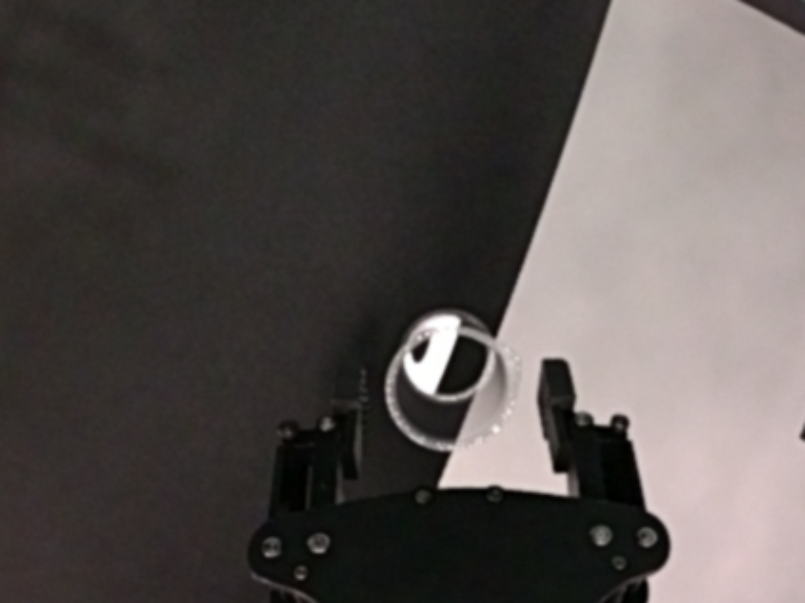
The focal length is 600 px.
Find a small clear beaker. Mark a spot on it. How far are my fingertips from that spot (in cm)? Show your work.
Where the fingertips would meet: at (453, 388), depth ≈ 17.7 cm
Small clear beaker: at (448, 379), depth ≈ 21.9 cm
Forward = object depth - fingertip depth = 21.9 - 17.7 = 4.2 cm
Right of the fingertips ≈ -0.1 cm
Down from the fingertips ≈ 0.8 cm
Total distance = √(forward² + right² + down²) = √(4.2² + (-0.1)² + 0.8²) = 4.3 cm
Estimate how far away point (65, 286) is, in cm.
22.1
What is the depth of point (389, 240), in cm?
22.0
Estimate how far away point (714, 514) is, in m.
0.973
